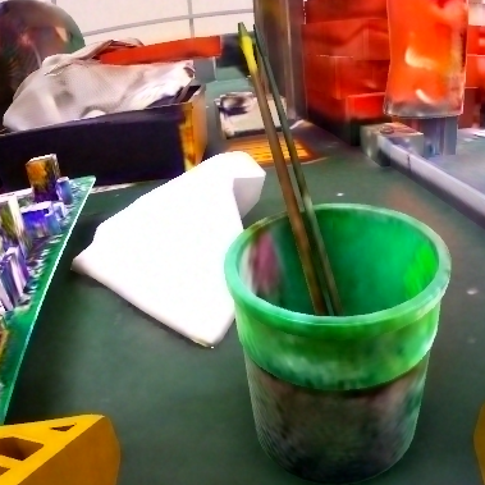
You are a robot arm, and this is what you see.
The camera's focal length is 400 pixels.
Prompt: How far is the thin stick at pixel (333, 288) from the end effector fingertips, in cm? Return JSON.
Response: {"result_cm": 4.5}

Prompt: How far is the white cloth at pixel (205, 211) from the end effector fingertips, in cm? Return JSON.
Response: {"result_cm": 15.8}

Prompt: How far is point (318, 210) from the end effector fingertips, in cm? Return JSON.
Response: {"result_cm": 6.6}

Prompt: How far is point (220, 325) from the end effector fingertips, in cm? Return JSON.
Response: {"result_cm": 10.0}

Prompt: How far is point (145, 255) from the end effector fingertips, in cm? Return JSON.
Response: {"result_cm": 14.7}

